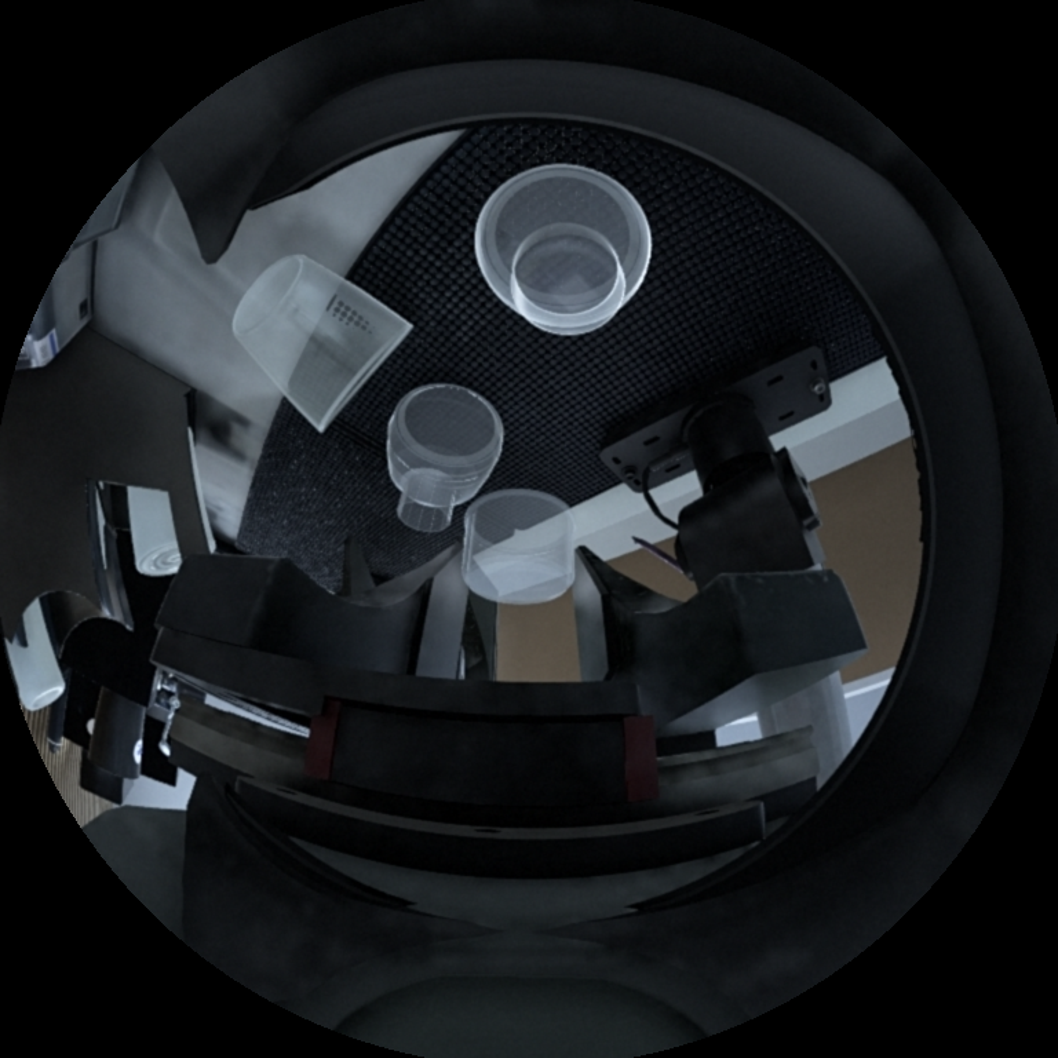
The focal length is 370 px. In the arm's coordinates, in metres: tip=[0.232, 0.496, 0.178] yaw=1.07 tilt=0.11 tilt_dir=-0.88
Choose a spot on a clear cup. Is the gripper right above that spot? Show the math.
Clear cup: at (291, 342)
Where the gripper would land: (535, 339)
Error right in the image: about -0.128 m
Error up in the image: about 0.051 m
Image right, in the arm's axes = (cos(yaw), sin(yaw)) = (cos(1.07), sin(1.07)) = (0.480, 0.877)
Image up, in the arm's axes = (-sin(yaw), cos(yaw)) = (-0.877, 0.480)
Move = error right * image right + error up * image up = -0.128 * (0.480, 0.877) + 0.051 * (-0.877, 0.480) = (-0.106, -0.088) m
New position = tip + move = (0.232, 0.496) + (-0.106, -0.088) = (0.126, 0.408) m
Distance to move = sqrt((-0.106)^2 + (-0.088)^2) = 0.138 m
Lined up (within 0.02 m)? 0.138 >= 0.02, so no
